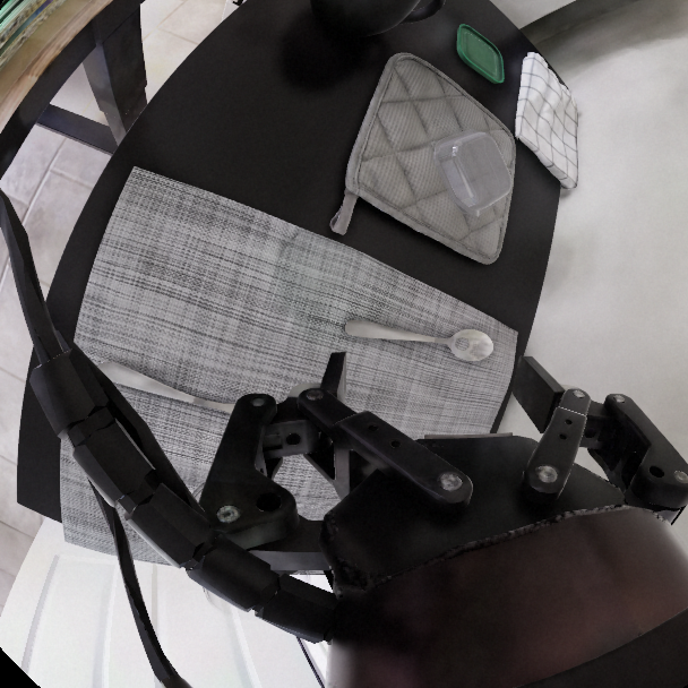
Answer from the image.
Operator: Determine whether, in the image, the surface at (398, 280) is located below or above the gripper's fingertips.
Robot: The surface at (398, 280) appears above the gripper's fingertips in the image.
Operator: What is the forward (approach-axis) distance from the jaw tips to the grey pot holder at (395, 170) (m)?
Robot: 0.16 m or so.
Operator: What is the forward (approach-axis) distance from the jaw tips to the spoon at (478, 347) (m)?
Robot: 0.17 m or so.
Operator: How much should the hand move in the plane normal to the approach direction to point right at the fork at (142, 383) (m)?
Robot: The gripper should go 0.20 m left and 0.03 m down.
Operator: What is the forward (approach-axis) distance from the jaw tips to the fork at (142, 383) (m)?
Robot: 0.02 m or so.
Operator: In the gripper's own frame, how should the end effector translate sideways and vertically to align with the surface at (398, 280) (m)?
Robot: In the gripper frame, pointing the fingers straight at the surface at (398, 280) calls for a shift of 0.01 m left and 0.01 m up.
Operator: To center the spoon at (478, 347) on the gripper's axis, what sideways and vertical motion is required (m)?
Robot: It's 0.09 m right and 0.07 m down.
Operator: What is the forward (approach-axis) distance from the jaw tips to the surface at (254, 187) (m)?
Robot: 0.11 m or so.
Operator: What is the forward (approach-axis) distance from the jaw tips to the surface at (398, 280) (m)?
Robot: 0.15 m or so.
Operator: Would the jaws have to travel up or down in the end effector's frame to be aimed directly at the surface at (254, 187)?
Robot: For pointing at the surface at (254, 187), the required vertical shift in the tool frame is up.
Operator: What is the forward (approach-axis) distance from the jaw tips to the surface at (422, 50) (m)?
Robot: 0.24 m or so.
